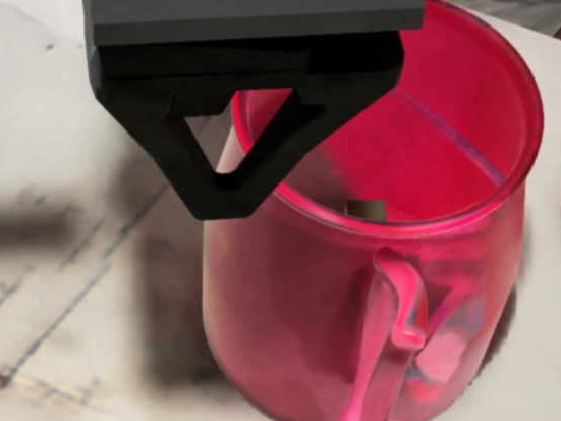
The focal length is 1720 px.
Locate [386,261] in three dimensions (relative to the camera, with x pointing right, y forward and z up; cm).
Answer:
(2.9, 47.1, -1.4)

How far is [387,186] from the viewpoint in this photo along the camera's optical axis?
0.606 m

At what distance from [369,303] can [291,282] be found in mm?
26

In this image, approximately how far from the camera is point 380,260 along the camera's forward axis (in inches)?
18.59

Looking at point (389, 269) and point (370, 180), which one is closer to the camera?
point (389, 269)

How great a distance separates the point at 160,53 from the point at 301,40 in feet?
0.100

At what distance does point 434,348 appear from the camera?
51.8cm

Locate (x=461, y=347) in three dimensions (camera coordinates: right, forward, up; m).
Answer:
(0.055, 0.527, -0.042)

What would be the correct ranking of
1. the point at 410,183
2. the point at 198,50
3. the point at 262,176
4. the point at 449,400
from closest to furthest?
1. the point at 198,50
2. the point at 262,176
3. the point at 449,400
4. the point at 410,183

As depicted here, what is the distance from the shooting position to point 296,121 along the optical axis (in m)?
0.394

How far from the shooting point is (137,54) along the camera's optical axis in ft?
1.163

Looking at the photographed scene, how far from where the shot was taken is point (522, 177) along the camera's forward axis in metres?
0.488

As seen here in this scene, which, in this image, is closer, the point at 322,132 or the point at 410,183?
the point at 322,132

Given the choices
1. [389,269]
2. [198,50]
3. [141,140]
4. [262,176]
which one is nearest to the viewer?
[198,50]

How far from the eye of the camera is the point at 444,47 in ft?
1.766

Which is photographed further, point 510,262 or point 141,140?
point 510,262

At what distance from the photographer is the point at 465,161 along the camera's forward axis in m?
0.576

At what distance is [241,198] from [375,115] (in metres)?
0.168

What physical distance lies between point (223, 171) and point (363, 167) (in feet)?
0.299

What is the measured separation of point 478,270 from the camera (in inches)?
19.88

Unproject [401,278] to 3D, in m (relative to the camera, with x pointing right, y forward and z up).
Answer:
(0.033, 0.465, -0.018)

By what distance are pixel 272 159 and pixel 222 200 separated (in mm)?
21

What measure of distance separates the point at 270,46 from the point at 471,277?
165 millimetres
